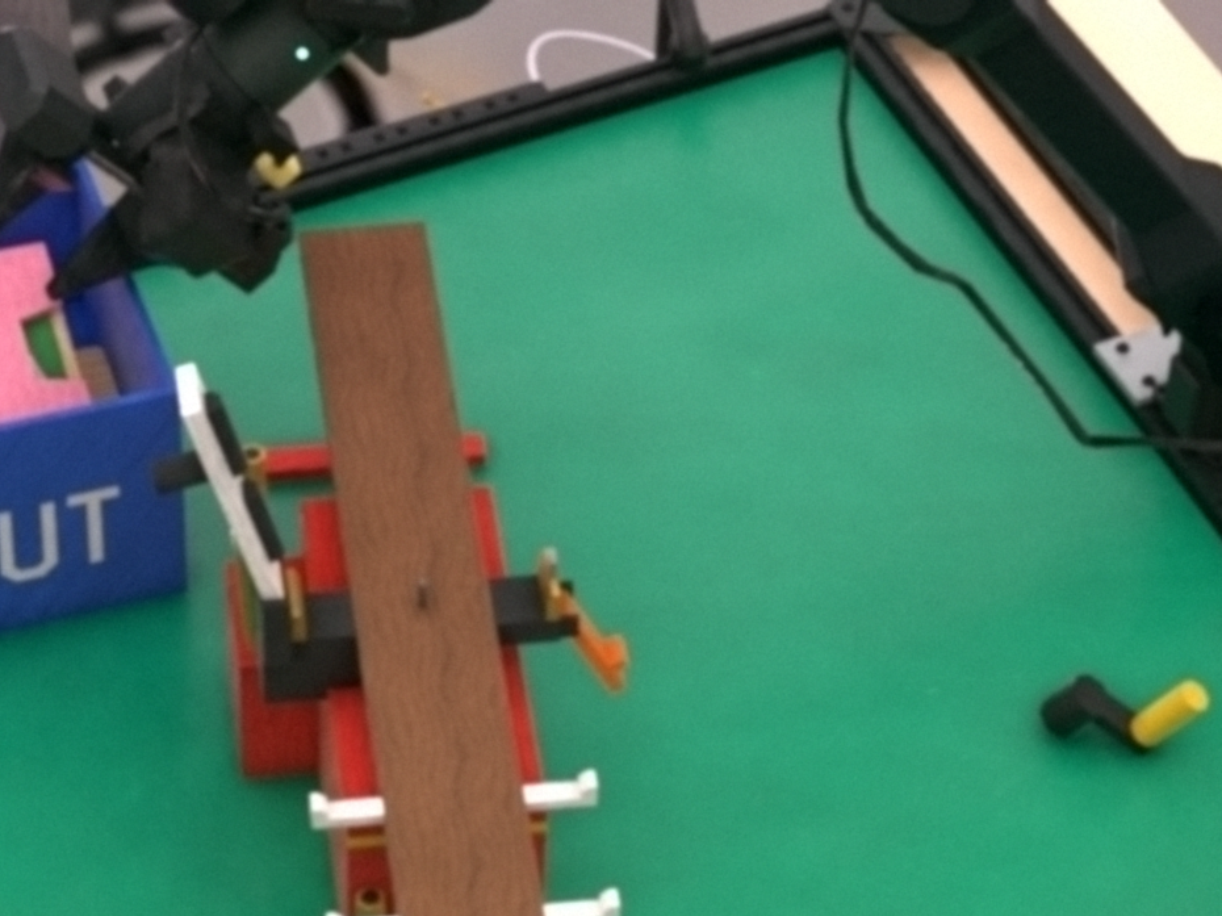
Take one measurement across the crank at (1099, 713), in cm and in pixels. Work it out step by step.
True size ≈ 7.4 cm
Opposite edges: (1039, 709), (1189, 721)
Apparent size = √((1189 - 1039)² + (721 - 709)²) = 150 px
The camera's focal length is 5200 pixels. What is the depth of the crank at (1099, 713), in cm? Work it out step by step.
Depth = focal length · true size / apparent size = 5200 · 7.4 / 150 = 256.5 cm
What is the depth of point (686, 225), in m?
2.797
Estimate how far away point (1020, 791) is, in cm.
252.1
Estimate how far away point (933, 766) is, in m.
2.532
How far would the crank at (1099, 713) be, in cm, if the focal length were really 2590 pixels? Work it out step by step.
Depth = focal length · true size / apparent size = 2590 · 7.4 / 150 = 127.8 cm
